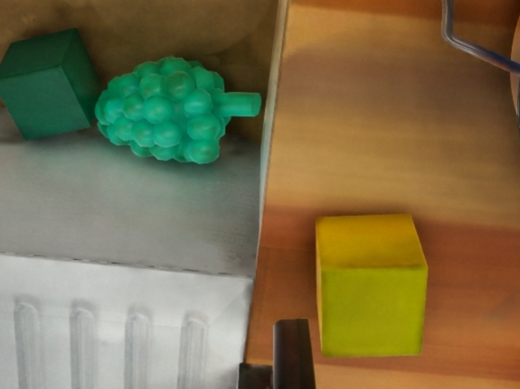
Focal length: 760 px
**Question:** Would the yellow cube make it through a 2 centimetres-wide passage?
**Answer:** no

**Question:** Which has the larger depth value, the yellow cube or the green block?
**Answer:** The green block, by depth.

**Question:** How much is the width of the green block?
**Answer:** About 4.1 centimetres, judging by the image.

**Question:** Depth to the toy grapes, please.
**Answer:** Estimated at 28.4 centimetres.

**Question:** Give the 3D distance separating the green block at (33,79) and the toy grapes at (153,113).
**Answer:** Around 4.7 centimetres.

